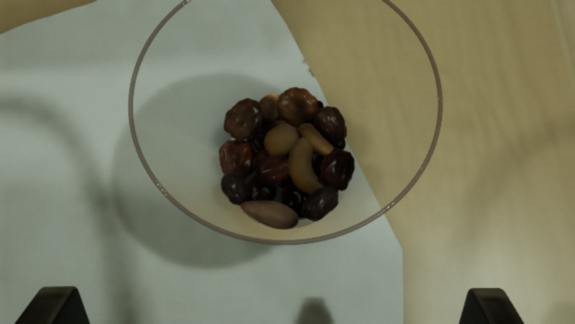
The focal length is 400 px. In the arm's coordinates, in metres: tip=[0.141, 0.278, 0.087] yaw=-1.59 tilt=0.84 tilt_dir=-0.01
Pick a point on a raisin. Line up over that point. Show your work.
Raisin: pixel (337, 127)
Spot straight below the gripper: (279, 287)
Gap right in the image ≈ 0.024 m
Gap up in the image ≈ 0.062 m
Image right, in the arm's axes = (cos(yaw), sin(yaw)) = (cos(-1.59), sin(-1.59)) = (-0.019, -1.000)
Image up, in the arm's axes = (-sin(yaw), cos(yaw)) = (1.000, -0.019)
Move = gap right · image right + gap up · image up = 0.024 · (-0.019, -1.000) + 0.062 · (1.000, -0.019) = (0.062, -0.025) m
New position = tip + move = (0.141, 0.278) + (0.062, -0.025) = (0.203, 0.253) m
Distance to move = √(0.062² + (-0.025)²) = 0.067 m
Lined up before moving (within 0.02 m)? 0.067 ≥ 0.02, so no
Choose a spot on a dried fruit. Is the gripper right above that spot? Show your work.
Dried fruit: pixel (339, 175)
Spot straight below the gripper: (279, 287)
Gap right in the image ≈ 0.023 m
Gap up in the image ≈ 0.041 m
Image right, in the arm's axes = (cos(yaw), sin(yaw)) = (cos(-1.59), sin(-1.59)) = (-0.019, -1.000)
Image up, in the arm's axes = (-sin(yaw), cos(yaw)) = (1.000, -0.019)
Move = gap right · image right + gap up · image up = 0.023 · (-0.019, -1.000) + 0.041 · (1.000, -0.019) = (0.041, -0.024) m
New position = tip + move = (0.141, 0.278) + (0.041, -0.024) = (0.182, 0.254) m
Distance to move = √(0.041² + (-0.024)²) = 0.048 m
Lined up (within 0.02 m)? 0.048 ≥ 0.02, so no
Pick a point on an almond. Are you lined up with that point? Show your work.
Almond: pixel (278, 220)
Spot straight below the gripper: (279, 287)
Gap right in the image ≈ 0.001 m
Gap up in the image ≈ 0.024 m
Image right, in the arm's axes = (cos(yaw), sin(yaw)) = (cos(-1.59), sin(-1.59)) = (-0.019, -1.000)
Image up, in the arm's axes = (-sin(yaw), cos(yaw)) = (1.000, -0.019)
Move = gap right · image right + gap up · image up = 0.001 · (-0.019, -1.000) + 0.024 · (1.000, -0.019) = (0.024, -0.001) m
New position = tip + move = (0.141, 0.278) + (0.024, -0.001) = (0.165, 0.277) m
Distance to move = √(0.024² + (-0.001)²) = 0.024 m
Lined up (within 0.02 m)? 0.024 ≥ 0.02, so no
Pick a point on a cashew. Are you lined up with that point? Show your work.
Cashew: pixel (305, 184)
Spot straight below the gripper: (279, 287)
Gap right in the image ≈ 0.010 m
Gap up in the image ≈ 0.038 m
Image right, in the arm's axes = (cos(yaw), sin(yaw)) = (cos(-1.59), sin(-1.59)) = (-0.019, -1.000)
Image up, in the arm's axes = (-sin(yaw), cos(yaw)) = (1.000, -0.019)
Move = gap right · image right + gap up · image up = 0.010 · (-0.019, -1.000) + 0.038 · (1.000, -0.019) = (0.038, -0.011) m
New position = tip + move = (0.141, 0.278) + (0.038, -0.011) = (0.179, 0.267) m
Distance to move = √(0.038² + (-0.011)²) = 0.040 m
Lined up (within 0.02 m)? 0.040 ≥ 0.02, so no
